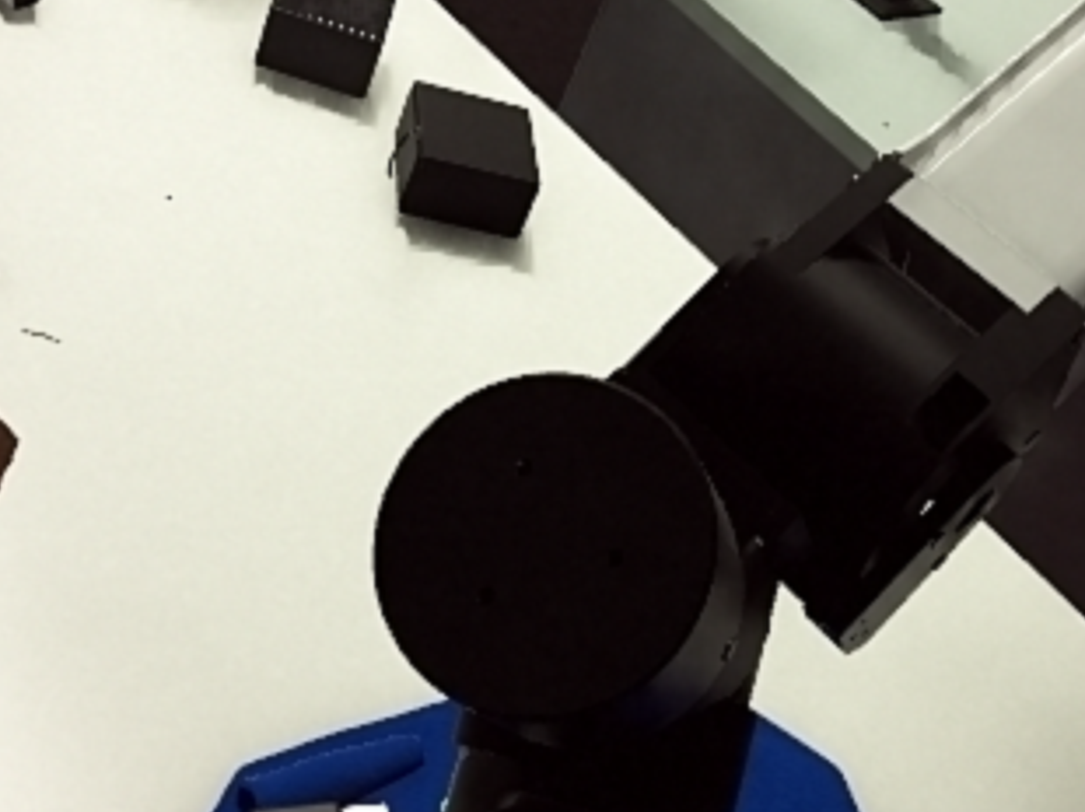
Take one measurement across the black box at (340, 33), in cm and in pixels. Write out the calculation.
Actual span ~ 4.9 cm
Opposite edges: (269, 10), (380, 47)
Apparent span = sqrt((380 - 269)**2 + (47 - 10)**2) = 117 px
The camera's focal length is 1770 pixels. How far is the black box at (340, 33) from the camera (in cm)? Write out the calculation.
Depth = focal length * actual span / apparent span = 1770 * 4.9 / 117 = 74.1 cm
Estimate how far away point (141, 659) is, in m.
0.499
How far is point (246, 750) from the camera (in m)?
0.487
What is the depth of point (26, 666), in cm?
48.4
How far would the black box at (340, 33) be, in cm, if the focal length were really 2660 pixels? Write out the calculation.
Depth = focal length * actual span / apparent span = 2660 * 4.9 / 117 = 111.4 cm
